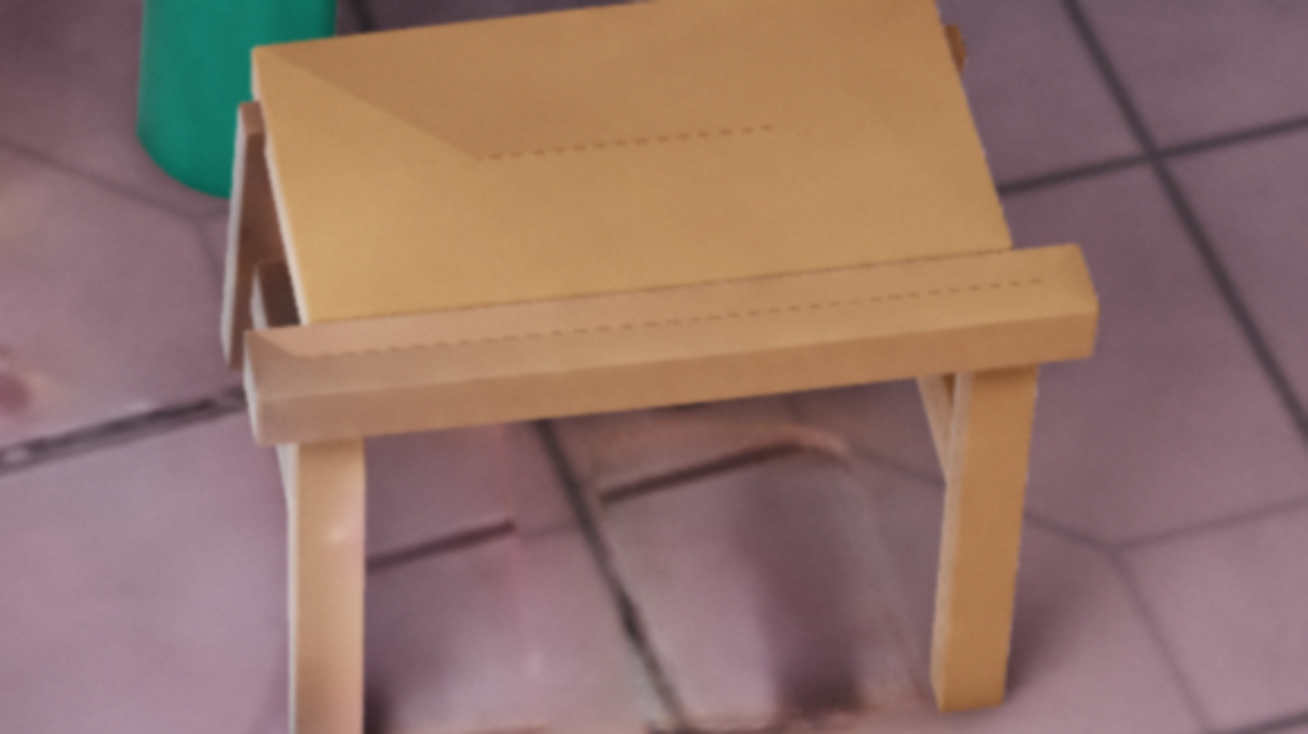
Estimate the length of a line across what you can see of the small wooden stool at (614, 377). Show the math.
Real size ≈ 32.1 cm
Endpoints: (253, 422), (1100, 317)
Size in the image = √((1100 - 253)² + (422 - 317)²) = 853 px
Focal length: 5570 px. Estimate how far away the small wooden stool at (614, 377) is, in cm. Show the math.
Depth = focal length × real size / size in the image = 5570 × 32.1 / 853 = 209.6 cm
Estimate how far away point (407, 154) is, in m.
2.126
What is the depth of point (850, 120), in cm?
214.8
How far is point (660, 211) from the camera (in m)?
2.112
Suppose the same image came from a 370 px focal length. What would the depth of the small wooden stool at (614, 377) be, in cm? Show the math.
Depth = focal length × real size / size in the image = 370 × 32.1 / 853 = 13.9 cm
